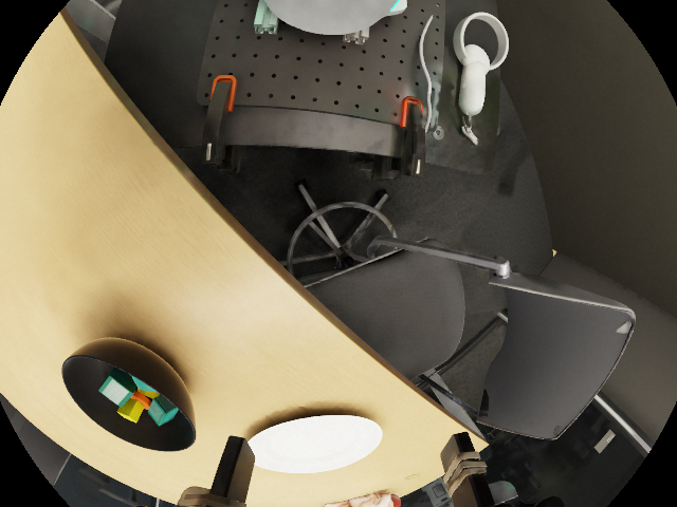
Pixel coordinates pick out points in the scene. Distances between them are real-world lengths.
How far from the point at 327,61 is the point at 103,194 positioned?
0.904 ft

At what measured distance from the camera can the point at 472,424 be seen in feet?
2.45

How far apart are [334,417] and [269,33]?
1.601ft

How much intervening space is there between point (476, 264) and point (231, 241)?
1.061 ft

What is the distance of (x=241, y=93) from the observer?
0.766ft

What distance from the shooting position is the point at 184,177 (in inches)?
6.86

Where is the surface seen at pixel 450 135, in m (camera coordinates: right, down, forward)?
(0.162, -0.171, 0.317)

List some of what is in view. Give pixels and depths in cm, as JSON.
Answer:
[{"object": "chair", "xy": [522, 397], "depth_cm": 42.6}, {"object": "black bowl", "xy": [172, 437], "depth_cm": 21.5}, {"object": "white plate", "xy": [297, 442], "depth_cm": 32.9}, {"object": "controller", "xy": [472, 85], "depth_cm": 26.5}, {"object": "yellow block", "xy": [132, 405], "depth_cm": 20.3}]

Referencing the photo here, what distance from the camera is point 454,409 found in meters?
0.85

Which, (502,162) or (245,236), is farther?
(502,162)

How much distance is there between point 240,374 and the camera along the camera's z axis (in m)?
0.26

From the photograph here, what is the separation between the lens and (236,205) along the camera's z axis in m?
1.13

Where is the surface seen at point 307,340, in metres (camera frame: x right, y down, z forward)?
(-0.033, 0.092, 0.257)

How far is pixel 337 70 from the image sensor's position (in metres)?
0.25

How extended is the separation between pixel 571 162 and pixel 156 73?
202.4cm

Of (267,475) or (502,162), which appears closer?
(267,475)

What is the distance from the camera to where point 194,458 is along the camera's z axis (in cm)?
30.9
